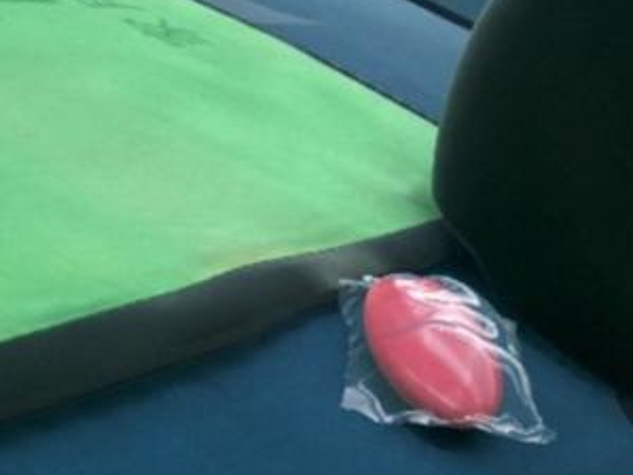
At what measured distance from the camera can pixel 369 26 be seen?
1.803ft

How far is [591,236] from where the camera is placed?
0.257 metres

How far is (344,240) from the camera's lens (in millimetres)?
270

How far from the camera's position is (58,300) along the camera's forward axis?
19.1 cm

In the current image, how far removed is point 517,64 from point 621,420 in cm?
7.4

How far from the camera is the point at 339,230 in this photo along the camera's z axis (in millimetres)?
275

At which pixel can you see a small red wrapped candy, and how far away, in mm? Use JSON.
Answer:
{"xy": [422, 370], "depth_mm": 210}

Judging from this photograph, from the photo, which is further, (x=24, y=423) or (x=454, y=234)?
(x=454, y=234)

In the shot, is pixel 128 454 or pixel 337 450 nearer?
pixel 128 454

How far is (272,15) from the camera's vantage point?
1.596 feet

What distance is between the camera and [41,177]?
23.5 centimetres

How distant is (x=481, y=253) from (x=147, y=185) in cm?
7.1

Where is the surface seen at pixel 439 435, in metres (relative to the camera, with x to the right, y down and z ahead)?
(0.019, 0.031, 0.216)

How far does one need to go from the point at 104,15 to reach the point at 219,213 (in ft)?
0.389

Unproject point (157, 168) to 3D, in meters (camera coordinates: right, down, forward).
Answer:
(-0.030, -0.013, 0.266)

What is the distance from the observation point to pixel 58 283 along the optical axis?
0.642 ft

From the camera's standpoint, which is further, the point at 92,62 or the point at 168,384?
the point at 92,62
